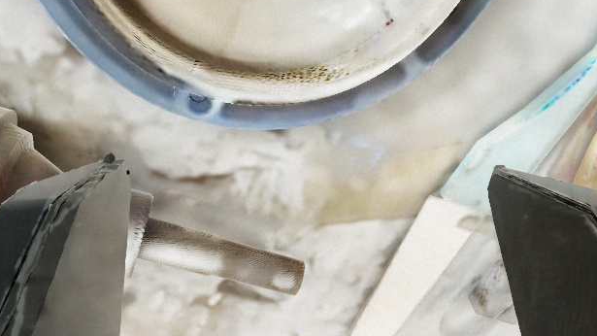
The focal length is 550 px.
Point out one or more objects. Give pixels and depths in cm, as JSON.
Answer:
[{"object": "knife", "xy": [383, 308], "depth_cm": 19.3}]

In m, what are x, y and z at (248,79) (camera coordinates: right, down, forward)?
(-0.013, -0.023, 0.143)

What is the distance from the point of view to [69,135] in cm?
15.8

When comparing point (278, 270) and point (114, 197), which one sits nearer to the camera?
point (114, 197)

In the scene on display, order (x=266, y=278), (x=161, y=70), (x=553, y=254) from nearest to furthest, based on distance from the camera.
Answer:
(x=553, y=254)
(x=161, y=70)
(x=266, y=278)

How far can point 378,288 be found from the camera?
0.19m

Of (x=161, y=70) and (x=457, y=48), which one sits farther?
(x=457, y=48)

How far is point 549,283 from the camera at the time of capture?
8.3 cm

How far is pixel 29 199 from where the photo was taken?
0.232 feet

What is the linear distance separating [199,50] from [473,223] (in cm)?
10.1

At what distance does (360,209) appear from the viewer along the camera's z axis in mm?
178

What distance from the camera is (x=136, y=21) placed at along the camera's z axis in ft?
0.45

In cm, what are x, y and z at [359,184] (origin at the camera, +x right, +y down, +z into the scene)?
(1.9, 0.6, 17.4)

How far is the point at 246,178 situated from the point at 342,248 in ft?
0.14

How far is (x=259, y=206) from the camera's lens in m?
0.17

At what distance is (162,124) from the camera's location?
159mm

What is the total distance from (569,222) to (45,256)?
69 mm

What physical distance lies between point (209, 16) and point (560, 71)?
9.9 cm
